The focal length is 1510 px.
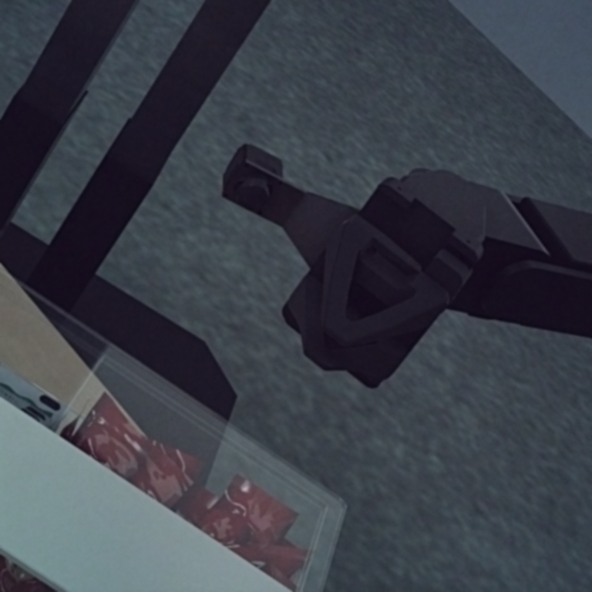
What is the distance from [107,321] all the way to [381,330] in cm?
105.5

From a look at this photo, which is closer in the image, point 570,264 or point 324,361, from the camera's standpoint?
point 324,361

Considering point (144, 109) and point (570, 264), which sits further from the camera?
point (144, 109)

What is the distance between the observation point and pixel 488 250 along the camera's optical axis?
86.7 cm

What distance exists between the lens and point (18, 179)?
4.471 feet

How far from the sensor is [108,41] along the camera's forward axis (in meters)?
1.281

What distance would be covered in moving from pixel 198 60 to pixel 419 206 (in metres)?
0.535

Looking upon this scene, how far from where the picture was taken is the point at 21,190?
53.85 inches

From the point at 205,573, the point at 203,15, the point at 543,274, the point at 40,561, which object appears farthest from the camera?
the point at 203,15

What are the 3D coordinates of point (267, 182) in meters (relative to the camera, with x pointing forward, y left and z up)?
(0.805, 0.015, 0.061)

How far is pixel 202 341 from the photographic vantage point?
1.832 metres

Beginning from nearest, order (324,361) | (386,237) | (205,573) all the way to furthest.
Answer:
(205,573) < (324,361) < (386,237)

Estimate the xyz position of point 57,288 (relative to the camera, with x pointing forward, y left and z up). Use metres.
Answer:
(1.417, 0.224, 0.007)

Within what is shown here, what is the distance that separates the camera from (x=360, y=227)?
2.526 ft

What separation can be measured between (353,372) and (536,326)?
0.158 m

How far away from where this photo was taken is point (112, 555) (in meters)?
0.564

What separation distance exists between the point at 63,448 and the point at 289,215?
26.4 centimetres

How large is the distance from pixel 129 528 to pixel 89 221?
819 mm

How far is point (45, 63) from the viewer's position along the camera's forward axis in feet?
4.270

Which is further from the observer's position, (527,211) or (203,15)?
(203,15)

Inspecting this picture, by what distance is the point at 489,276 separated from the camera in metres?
0.885

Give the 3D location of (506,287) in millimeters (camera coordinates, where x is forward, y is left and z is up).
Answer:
(884, -123, 5)

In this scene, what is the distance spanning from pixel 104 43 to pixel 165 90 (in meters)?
0.065
